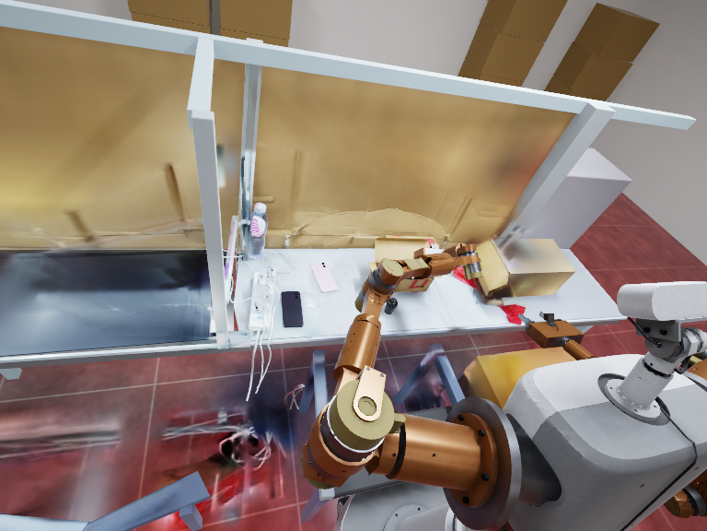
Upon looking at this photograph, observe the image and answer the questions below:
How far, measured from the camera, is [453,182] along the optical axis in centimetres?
132.9

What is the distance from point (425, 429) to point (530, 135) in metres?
1.134

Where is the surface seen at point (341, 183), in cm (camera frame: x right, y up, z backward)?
(-4.1, 28.8, -124.3)

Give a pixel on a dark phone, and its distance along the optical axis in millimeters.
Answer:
[295,321], 1149 millimeters

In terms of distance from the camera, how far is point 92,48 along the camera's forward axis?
79.4 centimetres

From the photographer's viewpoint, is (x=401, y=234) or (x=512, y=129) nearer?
(x=512, y=129)

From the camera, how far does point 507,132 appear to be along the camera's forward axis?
120.1cm

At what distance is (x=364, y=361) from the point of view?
0.609 meters

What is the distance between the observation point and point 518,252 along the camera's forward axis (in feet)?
4.705

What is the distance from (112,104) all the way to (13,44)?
0.633ft

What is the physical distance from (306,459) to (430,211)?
111.5 cm

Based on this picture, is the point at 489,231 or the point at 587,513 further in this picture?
the point at 489,231

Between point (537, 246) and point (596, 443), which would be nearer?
point (596, 443)

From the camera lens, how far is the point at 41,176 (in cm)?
94.8

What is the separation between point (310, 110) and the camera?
3.331ft

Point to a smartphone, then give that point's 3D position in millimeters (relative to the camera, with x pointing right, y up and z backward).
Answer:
(326, 281), at (-100, -59, -1292)

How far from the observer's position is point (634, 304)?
17.17 inches

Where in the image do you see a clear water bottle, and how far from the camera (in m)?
[258, 250], 1.263 m

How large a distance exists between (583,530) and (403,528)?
78.3 cm

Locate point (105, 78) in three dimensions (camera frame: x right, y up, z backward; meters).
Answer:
(-0.591, 0.444, -0.838)

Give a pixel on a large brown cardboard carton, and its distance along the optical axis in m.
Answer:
[534, 268], 1.383 m
